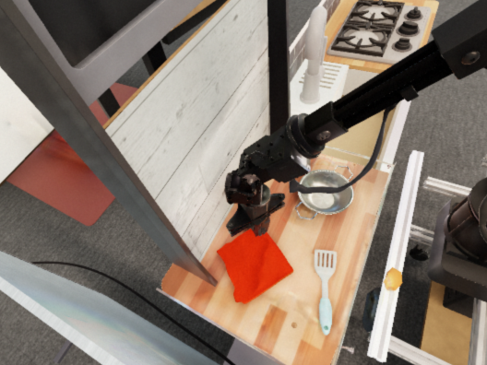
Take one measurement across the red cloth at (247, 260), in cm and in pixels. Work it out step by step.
Real size ≈ 10.2 cm
Edges: (233, 239), (267, 290)
Size in pixels = √((267 - 233)² + (290 - 239)²) = 61 px
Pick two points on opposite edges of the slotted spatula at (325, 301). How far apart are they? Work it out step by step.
Real size ≈ 12.2 cm
Edges: (325, 250), (325, 334)
Size in pixels = 334 - 250 = 84 px
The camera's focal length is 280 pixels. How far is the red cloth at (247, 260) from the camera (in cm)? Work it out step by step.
Distance = focal length · real size / size in pixels = 280 · 10.2 / 61 = 46.8 cm
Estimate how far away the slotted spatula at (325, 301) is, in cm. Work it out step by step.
Distance = focal length · real size / size in pixels = 280 · 12.2 / 84 = 40.7 cm
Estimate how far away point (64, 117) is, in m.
0.202
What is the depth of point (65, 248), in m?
1.162
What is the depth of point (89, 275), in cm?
108.0
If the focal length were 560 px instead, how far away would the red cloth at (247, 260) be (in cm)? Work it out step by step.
Distance = focal length · real size / size in pixels = 560 · 10.2 / 61 = 93.6 cm
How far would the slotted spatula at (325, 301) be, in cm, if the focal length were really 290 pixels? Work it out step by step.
Distance = focal length · real size / size in pixels = 290 · 12.2 / 84 = 42.1 cm
